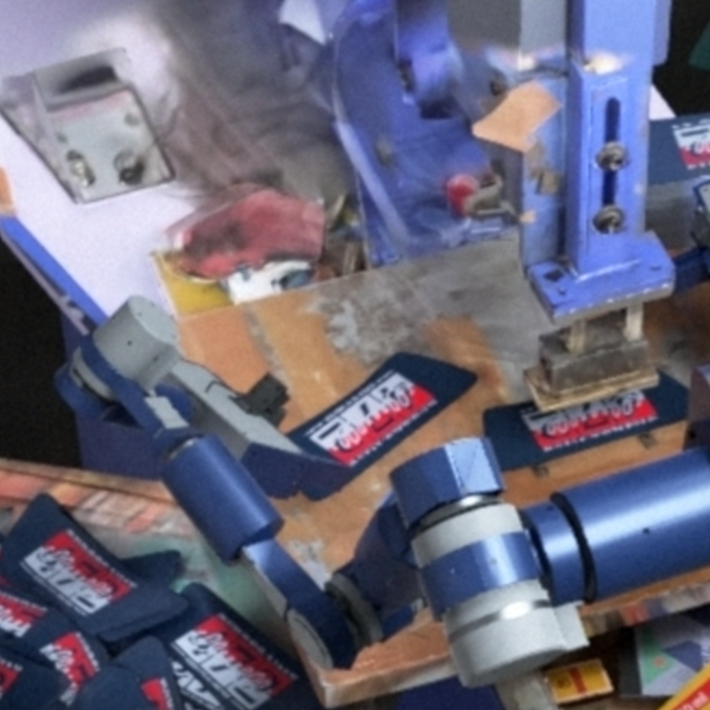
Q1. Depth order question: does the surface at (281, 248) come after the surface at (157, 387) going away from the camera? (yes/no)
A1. yes

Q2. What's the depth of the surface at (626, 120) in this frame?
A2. 2.41 meters

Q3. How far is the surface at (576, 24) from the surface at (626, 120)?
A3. 0.11 meters

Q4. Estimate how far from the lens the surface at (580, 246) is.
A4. 2.49 meters

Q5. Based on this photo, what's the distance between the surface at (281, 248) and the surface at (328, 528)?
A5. 0.41 meters

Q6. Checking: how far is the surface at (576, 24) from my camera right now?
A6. 2.35 meters

